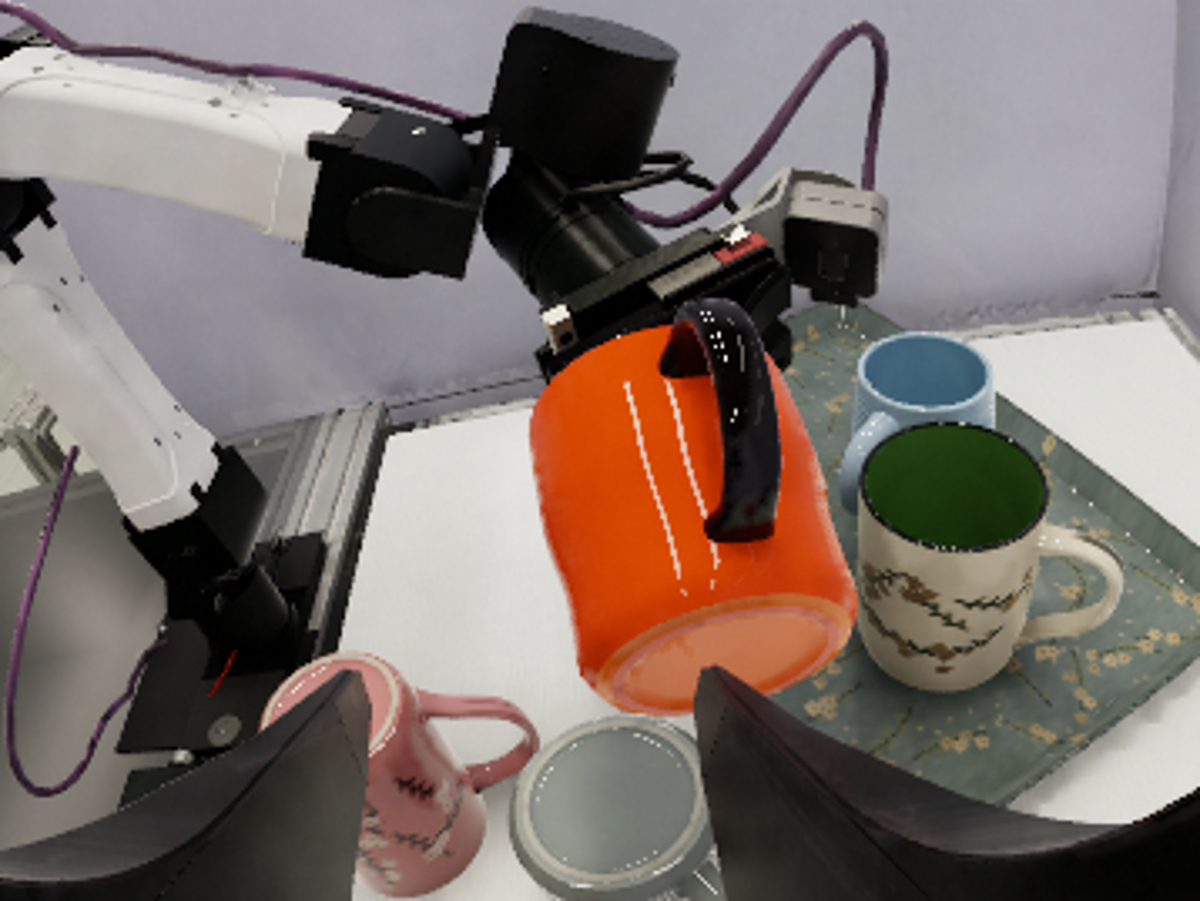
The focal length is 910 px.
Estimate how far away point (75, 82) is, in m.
0.343
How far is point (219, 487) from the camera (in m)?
0.540
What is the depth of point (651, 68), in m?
0.324
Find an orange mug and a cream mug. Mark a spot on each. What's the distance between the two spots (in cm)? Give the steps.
Orange mug: pixel (722, 547), depth ≈ 21.8 cm
Cream mug: pixel (946, 530), depth ≈ 51.0 cm
Gap across the image ≈ 20.5 cm
Depth gap = 51.0 − 21.8 = 29.2 cm
Total distance = √(gap across the image² + depth gap²) = √(20.5² + 29.2²) = 35.7 cm
